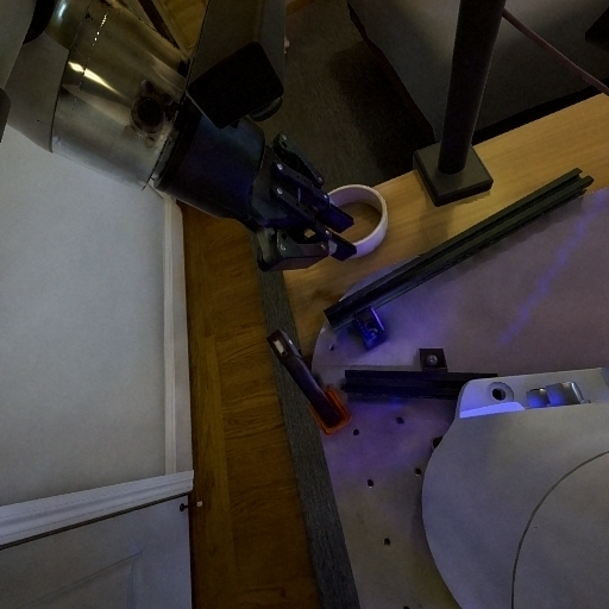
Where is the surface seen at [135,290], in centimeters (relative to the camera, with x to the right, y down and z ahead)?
(-65.6, -5.3, 114.8)

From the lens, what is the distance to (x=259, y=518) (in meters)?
0.986

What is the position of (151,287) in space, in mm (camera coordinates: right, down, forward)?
(-643, -73, 1250)

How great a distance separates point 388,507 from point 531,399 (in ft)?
0.451

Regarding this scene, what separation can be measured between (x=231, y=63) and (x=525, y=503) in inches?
7.22

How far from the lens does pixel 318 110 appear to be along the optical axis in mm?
1667

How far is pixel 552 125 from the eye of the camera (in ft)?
1.076

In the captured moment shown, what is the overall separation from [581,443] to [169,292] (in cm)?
142.3

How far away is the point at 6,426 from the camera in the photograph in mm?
640

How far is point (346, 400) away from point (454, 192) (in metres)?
0.246

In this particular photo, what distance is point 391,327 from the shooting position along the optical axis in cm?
29.0

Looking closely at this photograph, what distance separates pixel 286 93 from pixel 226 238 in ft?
3.415

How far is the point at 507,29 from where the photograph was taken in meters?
0.750

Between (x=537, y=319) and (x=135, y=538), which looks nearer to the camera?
(x=537, y=319)

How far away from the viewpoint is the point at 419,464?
0.241 m

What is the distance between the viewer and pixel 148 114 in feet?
0.476

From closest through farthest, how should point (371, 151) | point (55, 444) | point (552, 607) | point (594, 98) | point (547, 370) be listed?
point (552, 607), point (547, 370), point (594, 98), point (55, 444), point (371, 151)

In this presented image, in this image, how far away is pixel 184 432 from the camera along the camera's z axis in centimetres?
113.6

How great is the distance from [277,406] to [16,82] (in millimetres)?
1088

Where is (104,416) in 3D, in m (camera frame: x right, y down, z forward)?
(-0.580, 0.325, 0.858)

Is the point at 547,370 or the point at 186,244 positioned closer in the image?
the point at 547,370

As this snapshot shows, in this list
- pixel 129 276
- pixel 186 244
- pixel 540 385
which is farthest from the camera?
pixel 186 244

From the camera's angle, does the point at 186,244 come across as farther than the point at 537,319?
Yes
